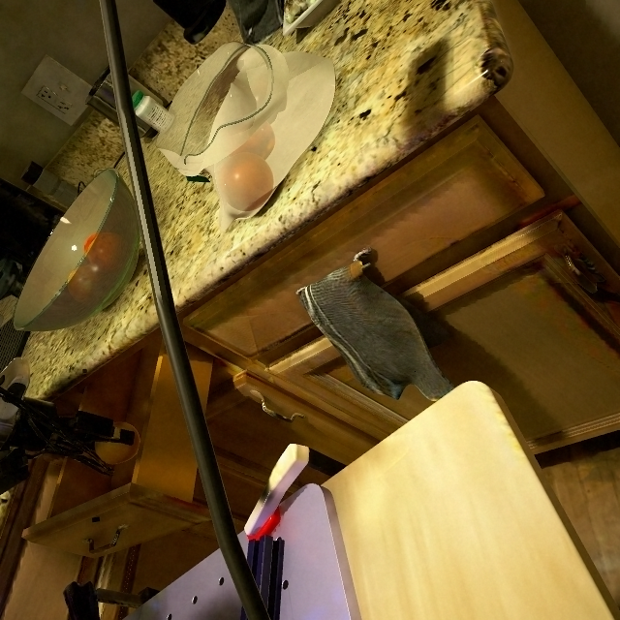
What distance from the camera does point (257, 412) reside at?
1.111 m

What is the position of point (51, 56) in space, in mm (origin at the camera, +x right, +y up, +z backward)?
(-528, 518, -1233)

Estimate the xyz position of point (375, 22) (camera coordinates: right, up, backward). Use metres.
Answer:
(0.080, 0.350, -0.735)

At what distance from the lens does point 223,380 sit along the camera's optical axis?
1.046m

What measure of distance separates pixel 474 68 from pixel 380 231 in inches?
8.72

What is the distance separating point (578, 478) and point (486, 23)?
97.8 cm

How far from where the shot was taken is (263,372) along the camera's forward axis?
3.352ft

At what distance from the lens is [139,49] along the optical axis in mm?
1216

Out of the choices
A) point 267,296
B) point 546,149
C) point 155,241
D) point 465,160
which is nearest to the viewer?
point 155,241

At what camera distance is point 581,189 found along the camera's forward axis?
75.0 centimetres

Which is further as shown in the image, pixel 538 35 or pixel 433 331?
pixel 538 35

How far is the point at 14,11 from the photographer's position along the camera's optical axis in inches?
45.69

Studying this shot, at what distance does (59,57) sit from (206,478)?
135.1 cm

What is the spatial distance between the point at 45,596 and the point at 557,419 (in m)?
0.909

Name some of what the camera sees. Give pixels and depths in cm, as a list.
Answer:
- translucent produce bag (249,151): 67.8 cm
- striped towel (340,303): 74.5 cm
- drawer (381,227): 70.8 cm
- bowl (111,261): 84.7 cm
- white tray (318,12): 85.9 cm

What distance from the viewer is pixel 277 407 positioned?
107.6 cm

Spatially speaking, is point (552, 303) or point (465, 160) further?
point (552, 303)

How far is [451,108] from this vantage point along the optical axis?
55.5 cm
